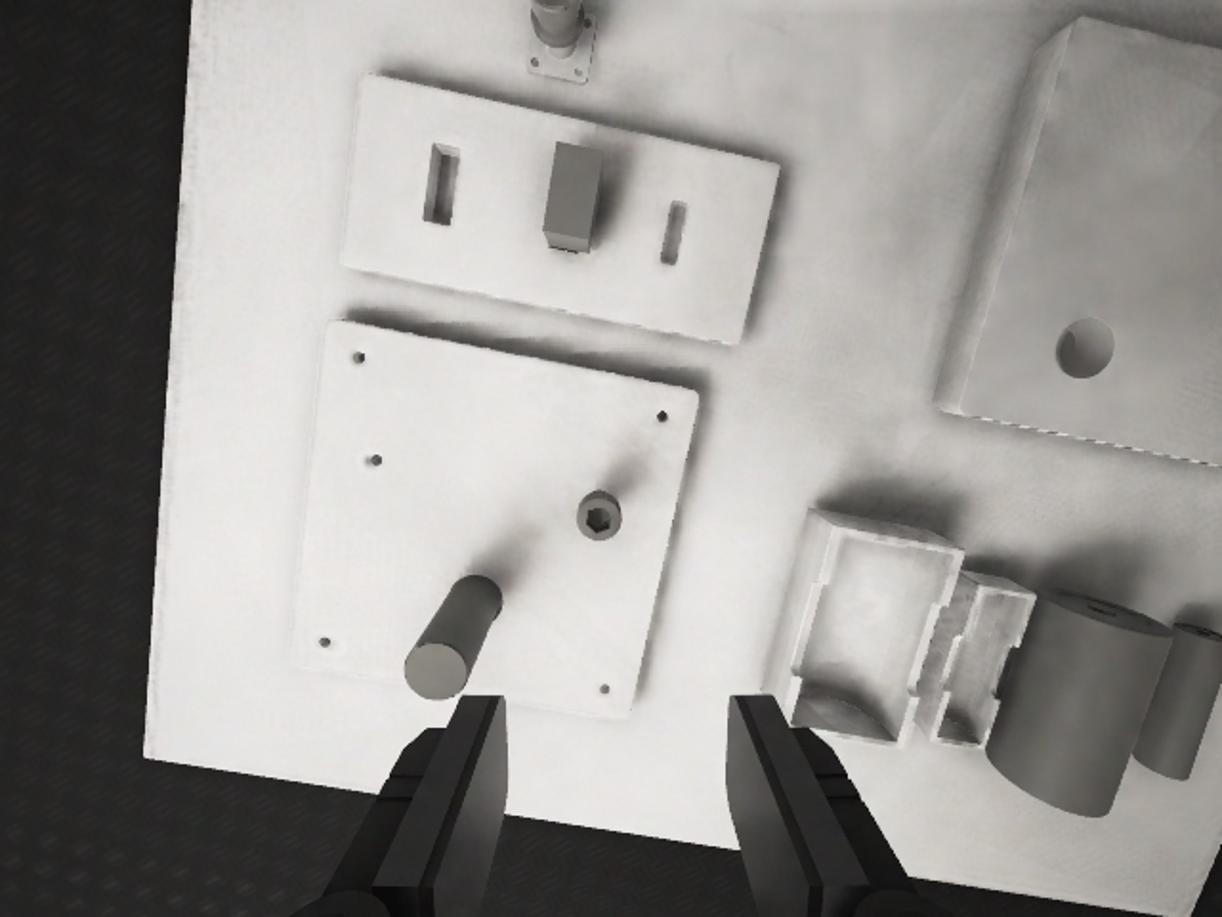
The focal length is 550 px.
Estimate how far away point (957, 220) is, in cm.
16.5
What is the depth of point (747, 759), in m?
0.084
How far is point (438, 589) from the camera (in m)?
0.173
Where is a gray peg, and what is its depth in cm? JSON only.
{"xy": [451, 663], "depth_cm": 13.2}
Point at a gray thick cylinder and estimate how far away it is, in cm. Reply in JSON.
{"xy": [1093, 694], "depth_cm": 15.9}
